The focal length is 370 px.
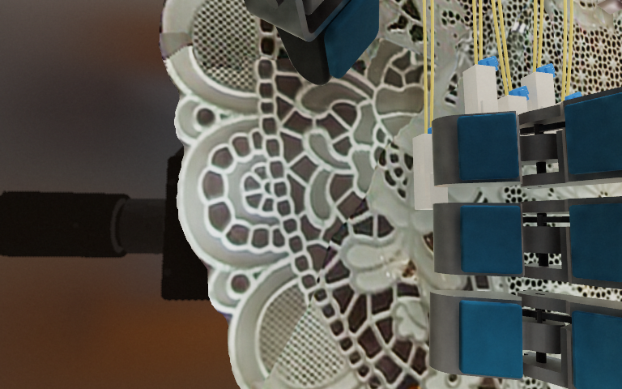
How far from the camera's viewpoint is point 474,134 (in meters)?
0.12

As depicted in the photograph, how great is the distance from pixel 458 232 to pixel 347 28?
2.93 inches

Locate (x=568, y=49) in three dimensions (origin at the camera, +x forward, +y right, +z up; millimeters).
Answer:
(175, 123, 69)

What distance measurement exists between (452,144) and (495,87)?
0.165 ft

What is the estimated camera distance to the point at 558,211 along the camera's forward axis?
0.12 m

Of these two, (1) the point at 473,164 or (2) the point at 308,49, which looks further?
(1) the point at 473,164

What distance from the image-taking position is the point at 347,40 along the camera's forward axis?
100mm

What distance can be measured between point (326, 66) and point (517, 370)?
0.11 metres

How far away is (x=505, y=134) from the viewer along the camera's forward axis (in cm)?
12.3

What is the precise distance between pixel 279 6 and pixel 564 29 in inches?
6.36

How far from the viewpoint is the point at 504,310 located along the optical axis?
0.376 ft

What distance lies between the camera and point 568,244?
0.381 feet

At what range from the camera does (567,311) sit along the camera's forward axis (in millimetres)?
113

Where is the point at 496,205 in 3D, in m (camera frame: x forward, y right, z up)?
(0.123, 0.062, -0.004)

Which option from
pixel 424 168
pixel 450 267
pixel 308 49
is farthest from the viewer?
pixel 424 168

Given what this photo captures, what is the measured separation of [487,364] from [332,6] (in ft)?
0.37

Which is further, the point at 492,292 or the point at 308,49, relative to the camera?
the point at 492,292

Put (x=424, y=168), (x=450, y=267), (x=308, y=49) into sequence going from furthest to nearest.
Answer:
(x=424, y=168), (x=450, y=267), (x=308, y=49)

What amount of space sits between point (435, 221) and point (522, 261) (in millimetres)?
30

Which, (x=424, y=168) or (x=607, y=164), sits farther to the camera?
(x=424, y=168)

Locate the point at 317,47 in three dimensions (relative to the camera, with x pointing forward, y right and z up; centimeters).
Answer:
(9.8, 0.2, 3.9)

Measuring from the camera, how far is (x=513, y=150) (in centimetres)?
12.2

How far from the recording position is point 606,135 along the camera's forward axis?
107 mm
